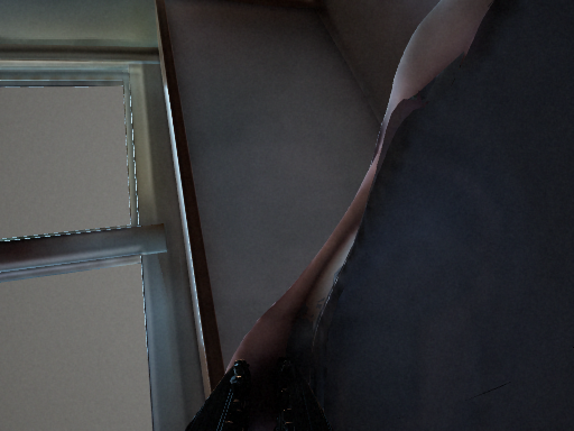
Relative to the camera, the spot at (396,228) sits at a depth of 0.084 metres.
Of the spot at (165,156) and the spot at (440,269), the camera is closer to the spot at (440,269).
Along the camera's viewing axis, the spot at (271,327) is 0.092 metres out.
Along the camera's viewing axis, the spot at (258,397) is 0.088 metres out.
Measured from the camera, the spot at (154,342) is 0.692 metres away.
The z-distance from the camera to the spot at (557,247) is 0.109 metres.
